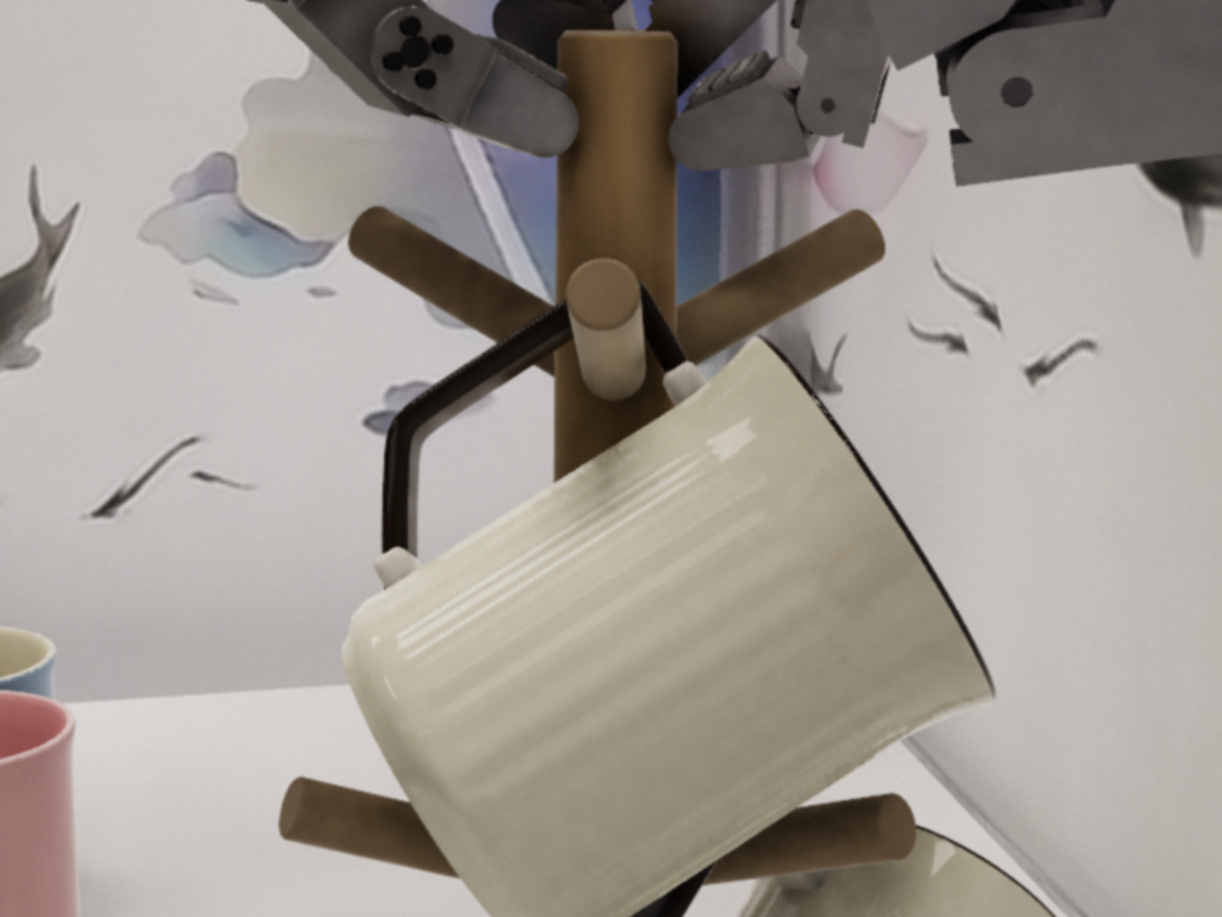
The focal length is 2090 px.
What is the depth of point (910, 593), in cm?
35.9
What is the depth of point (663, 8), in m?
0.438
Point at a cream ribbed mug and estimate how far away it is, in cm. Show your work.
Location: (592, 616)
Edges: (376, 743), (858, 453)
Size in pixels = √((858 - 376)² + (743 - 453)²) = 563 px
True size ≈ 9.8 cm
Distance = focal length · true size / size in pixels = 2090 · 9.8 / 563 = 36.4 cm
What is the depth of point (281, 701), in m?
0.987
